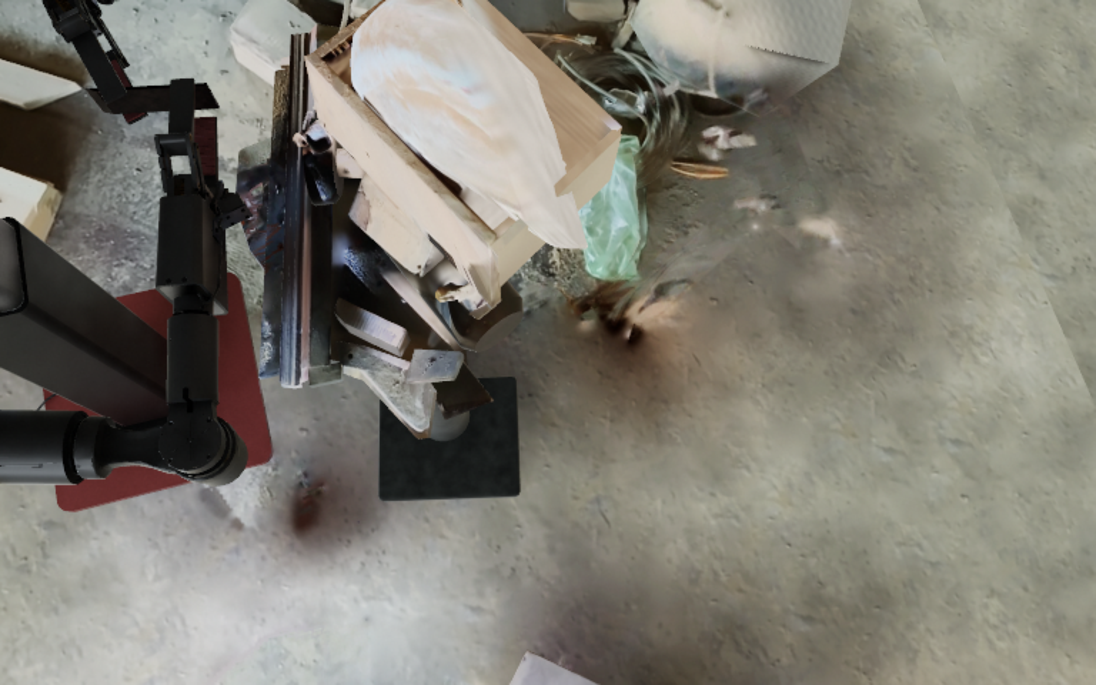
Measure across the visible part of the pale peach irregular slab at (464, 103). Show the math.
Physical size ~ 26.8 cm
Endpoints: (372, 11), (579, 218)
Apparent size = sqrt((579 - 372)**2 + (218 - 11)**2) = 293 px
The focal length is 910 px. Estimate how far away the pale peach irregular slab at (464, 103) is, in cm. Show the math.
Distance = focal length * physical size / apparent size = 910 * 26.8 / 293 = 83.2 cm
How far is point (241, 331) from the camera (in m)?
2.12
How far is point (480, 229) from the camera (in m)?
0.84
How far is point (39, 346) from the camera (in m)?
1.48
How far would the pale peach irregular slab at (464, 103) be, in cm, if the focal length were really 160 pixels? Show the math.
Distance = focal length * physical size / apparent size = 160 * 26.8 / 293 = 14.6 cm
